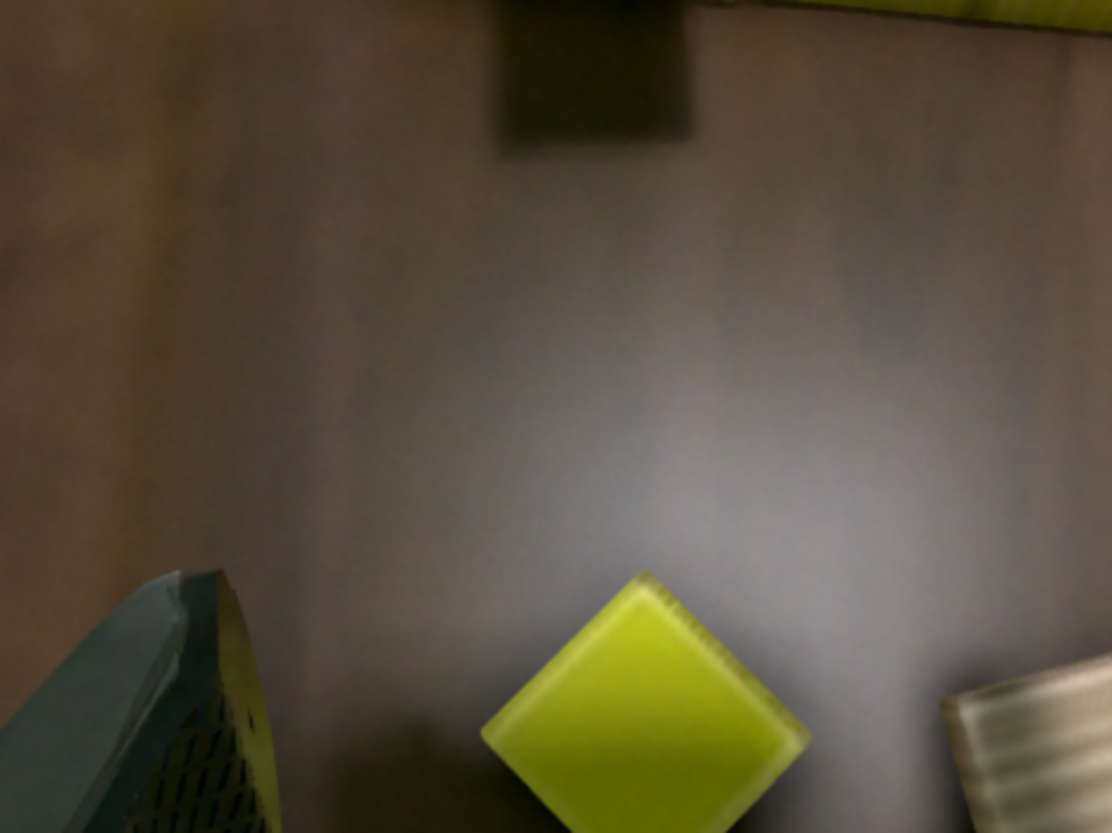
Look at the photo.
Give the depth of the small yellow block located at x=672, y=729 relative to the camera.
roughly 15.2 centimetres

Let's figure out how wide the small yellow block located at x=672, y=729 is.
roughly 3.1 centimetres

